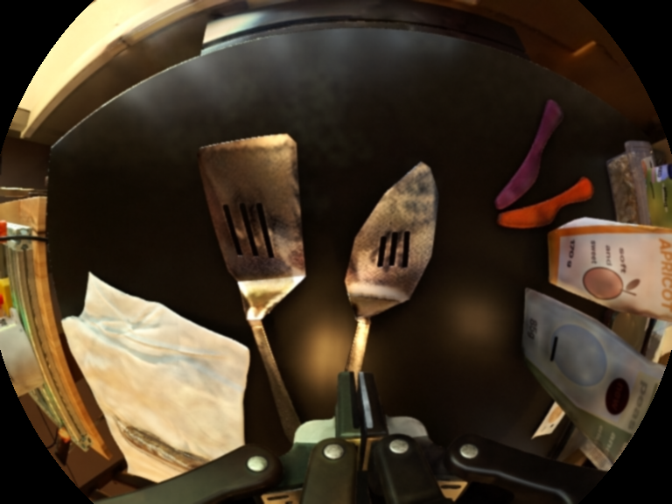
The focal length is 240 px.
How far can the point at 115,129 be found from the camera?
153 millimetres

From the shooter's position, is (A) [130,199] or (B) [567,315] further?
(A) [130,199]

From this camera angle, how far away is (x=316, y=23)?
430 millimetres

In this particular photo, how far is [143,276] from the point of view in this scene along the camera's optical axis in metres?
0.17

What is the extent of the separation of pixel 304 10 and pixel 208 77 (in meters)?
0.57

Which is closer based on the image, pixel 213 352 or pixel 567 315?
pixel 567 315

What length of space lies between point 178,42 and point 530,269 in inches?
43.78

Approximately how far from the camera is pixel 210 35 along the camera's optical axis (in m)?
0.41

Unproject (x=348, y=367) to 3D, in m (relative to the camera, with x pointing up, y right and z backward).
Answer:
(-0.084, 0.009, -0.161)

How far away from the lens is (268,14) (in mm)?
412

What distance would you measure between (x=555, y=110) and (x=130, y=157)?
440mm

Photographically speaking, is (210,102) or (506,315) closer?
(210,102)

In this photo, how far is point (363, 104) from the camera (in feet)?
0.52

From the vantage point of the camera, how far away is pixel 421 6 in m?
0.41

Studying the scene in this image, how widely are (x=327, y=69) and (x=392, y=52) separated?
0.06 m

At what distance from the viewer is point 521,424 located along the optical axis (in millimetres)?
200

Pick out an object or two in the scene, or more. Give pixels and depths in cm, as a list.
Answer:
- slotted spatula [412, 194]: 13.4 cm
- purple knife [517, 187]: 16.2 cm
- orange knife [543, 212]: 16.4 cm
- pouch [568, 361]: 10.6 cm

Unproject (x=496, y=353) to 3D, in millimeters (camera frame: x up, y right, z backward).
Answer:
(-98, 155, -183)
